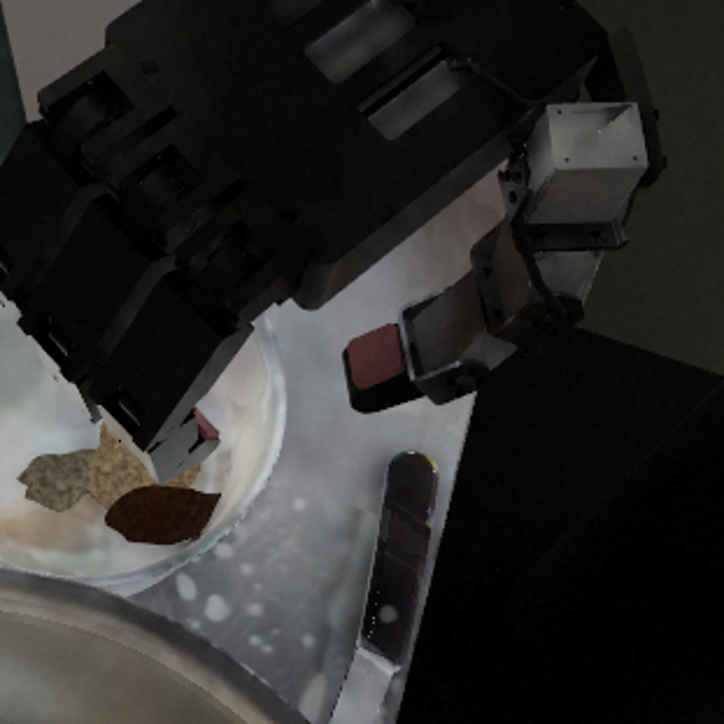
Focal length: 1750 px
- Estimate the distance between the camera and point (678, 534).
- 0.967 meters
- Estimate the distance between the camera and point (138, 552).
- 0.747 meters
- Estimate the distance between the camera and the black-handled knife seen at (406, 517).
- 0.766 meters
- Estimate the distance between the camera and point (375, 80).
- 0.565 meters
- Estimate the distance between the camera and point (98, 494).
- 0.753 meters
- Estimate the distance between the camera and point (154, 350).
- 0.554 meters
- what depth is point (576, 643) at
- 1.126 meters
